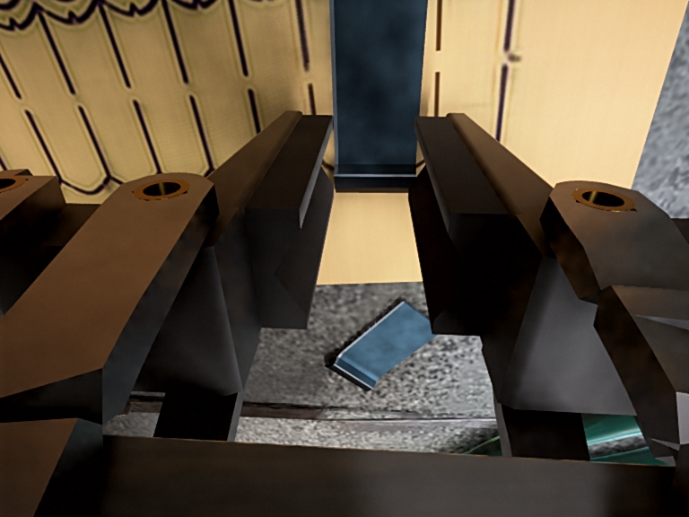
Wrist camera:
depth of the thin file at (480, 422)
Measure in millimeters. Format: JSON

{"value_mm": 207}

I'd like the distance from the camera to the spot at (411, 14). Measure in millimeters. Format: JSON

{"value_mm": 99}

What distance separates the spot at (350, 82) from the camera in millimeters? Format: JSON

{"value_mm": 108}

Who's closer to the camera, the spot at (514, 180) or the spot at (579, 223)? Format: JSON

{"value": "spot at (579, 223)"}

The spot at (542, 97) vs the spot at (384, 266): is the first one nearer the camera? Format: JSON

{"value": true}

